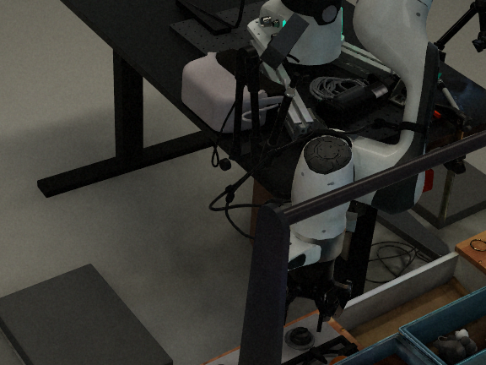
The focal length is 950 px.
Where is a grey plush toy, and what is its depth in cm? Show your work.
Position in the image: (451, 345)
Endpoints: (440, 354), (469, 337)
Size in pixels = √((469 - 440)² + (354 - 337)²) = 34 px
True size ≈ 5.2 cm
Depth = focal length · true size / size in pixels = 950 · 5.2 / 34 = 145.3 cm
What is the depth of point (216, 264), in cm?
263.7
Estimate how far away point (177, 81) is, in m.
1.996
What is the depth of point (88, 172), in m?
2.912
